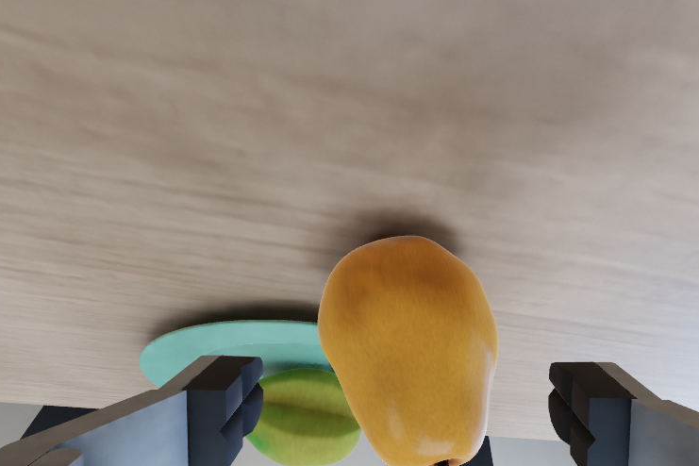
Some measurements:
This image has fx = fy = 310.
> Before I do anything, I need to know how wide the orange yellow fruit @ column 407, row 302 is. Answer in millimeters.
57 millimeters
